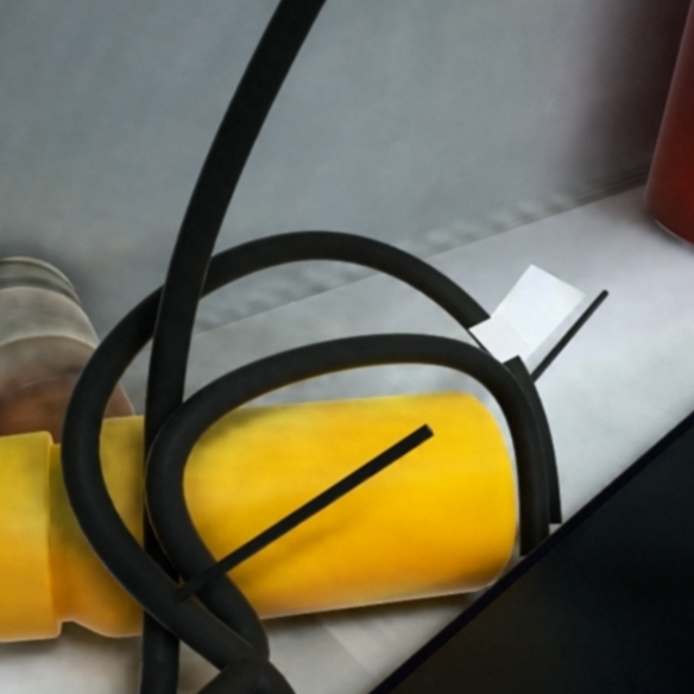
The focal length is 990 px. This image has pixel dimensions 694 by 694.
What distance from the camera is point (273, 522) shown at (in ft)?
0.53

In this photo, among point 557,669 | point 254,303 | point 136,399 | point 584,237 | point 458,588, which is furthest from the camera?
point 584,237

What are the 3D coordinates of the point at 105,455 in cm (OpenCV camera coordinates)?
(-3.9, 1.7, 16.0)

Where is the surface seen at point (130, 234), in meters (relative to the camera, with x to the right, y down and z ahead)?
(-0.052, -0.027, 0.240)

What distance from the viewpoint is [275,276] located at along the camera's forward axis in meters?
0.28

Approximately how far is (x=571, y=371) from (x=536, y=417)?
65mm

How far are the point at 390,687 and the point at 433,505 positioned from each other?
3.2cm

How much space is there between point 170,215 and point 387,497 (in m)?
0.11

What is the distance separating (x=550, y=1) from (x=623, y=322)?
0.330 feet

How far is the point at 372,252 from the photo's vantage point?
19.3cm

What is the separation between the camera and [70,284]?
0.23 m

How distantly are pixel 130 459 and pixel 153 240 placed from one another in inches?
3.82

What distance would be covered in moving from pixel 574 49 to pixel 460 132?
0.171ft

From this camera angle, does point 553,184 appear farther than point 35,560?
Yes

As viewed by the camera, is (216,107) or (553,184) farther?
(553,184)

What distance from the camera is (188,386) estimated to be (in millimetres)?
241

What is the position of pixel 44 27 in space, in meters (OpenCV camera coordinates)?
(-0.062, -0.065, 0.203)

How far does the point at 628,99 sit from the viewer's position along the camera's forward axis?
34.8 cm

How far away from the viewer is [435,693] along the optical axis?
0.467 ft

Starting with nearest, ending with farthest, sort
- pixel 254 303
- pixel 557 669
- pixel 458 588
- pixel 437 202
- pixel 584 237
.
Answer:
pixel 557 669 → pixel 458 588 → pixel 254 303 → pixel 437 202 → pixel 584 237

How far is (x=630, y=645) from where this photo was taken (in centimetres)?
14.3

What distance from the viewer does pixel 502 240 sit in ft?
1.05

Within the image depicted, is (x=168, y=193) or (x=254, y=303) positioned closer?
(x=168, y=193)
